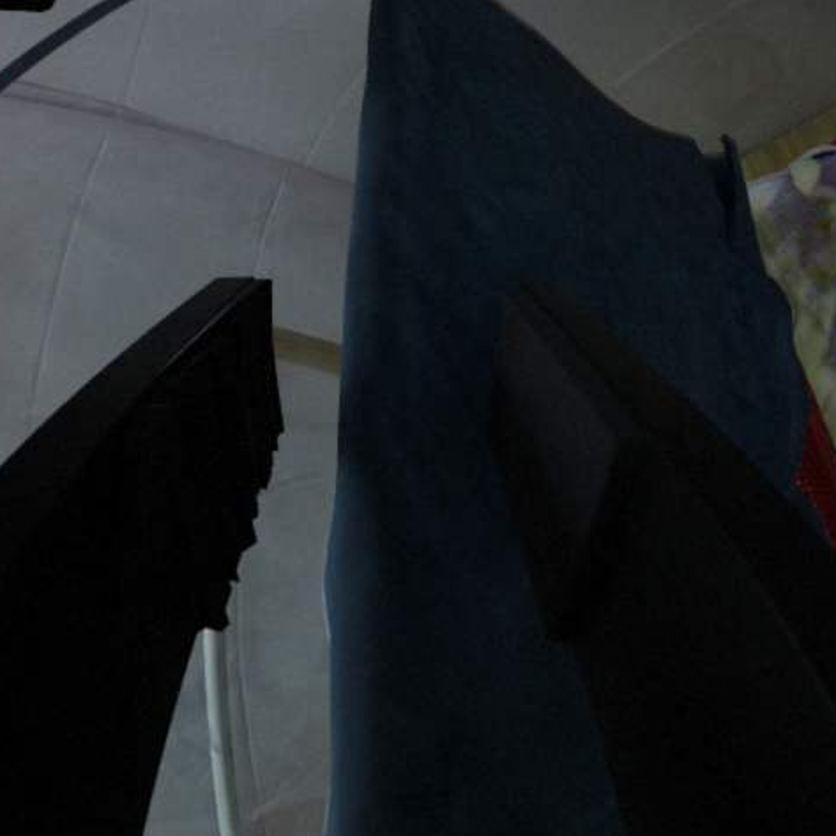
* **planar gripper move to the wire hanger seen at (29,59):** 7cm to the left / 6cm up
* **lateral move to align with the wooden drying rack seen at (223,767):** 10cm to the left
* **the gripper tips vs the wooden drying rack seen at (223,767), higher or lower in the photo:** higher
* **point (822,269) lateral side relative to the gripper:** right
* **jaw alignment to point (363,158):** 0cm to the left / 3cm up
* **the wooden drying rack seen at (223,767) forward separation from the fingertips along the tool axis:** 3cm
